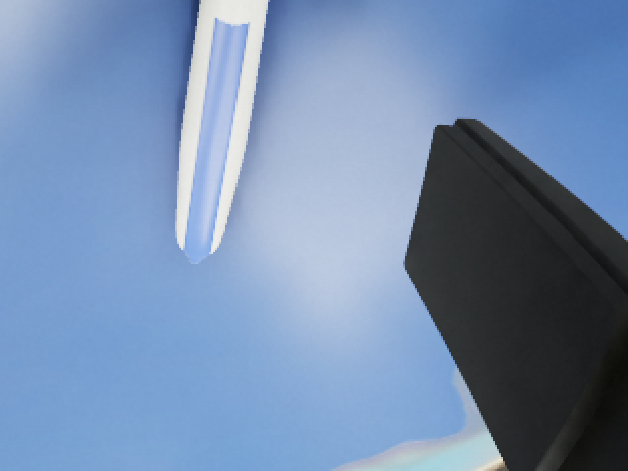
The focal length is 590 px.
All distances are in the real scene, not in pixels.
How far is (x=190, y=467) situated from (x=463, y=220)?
0.15 meters

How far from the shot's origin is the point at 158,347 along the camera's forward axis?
0.491ft

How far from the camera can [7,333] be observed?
0.14 metres

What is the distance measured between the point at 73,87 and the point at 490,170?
0.08 metres

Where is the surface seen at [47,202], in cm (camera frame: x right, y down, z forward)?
(-5.8, -0.7, 12.0)

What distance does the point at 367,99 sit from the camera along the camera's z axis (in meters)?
0.12

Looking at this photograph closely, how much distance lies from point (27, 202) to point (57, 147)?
0.02 m

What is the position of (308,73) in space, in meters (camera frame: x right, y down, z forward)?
(0.000, -0.031, 0.111)

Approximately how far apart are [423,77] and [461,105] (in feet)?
0.04

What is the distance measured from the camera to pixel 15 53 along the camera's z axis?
0.10 meters

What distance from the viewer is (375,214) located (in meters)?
0.13

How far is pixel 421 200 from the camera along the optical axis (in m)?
0.08

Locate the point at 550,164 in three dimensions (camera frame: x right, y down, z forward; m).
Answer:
(0.056, -0.016, 0.131)

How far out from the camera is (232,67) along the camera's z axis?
3.92 inches

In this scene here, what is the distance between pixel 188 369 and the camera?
0.512 feet

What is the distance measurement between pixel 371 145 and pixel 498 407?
2.89 inches

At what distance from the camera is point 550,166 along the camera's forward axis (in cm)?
13.2
